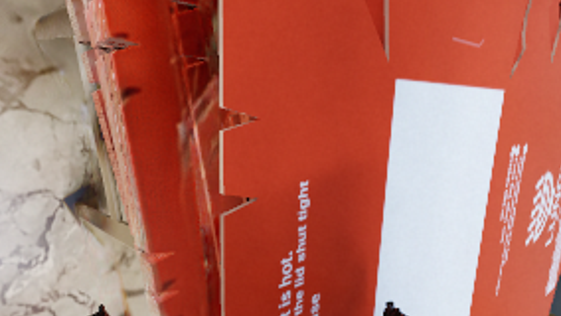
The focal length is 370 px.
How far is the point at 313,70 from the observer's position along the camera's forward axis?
0.349ft

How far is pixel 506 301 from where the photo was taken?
0.873 feet

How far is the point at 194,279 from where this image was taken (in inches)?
7.09

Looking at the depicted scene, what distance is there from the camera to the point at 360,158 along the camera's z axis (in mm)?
126

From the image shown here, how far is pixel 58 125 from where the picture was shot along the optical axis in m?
0.57

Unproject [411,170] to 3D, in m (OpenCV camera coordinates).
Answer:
(0.052, 0.007, 0.150)

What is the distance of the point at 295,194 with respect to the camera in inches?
4.23

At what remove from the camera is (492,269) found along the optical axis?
0.770 feet

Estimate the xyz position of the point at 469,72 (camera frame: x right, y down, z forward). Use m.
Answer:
(0.082, -0.035, 0.172)

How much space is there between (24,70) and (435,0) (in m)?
0.58

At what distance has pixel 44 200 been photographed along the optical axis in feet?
1.84
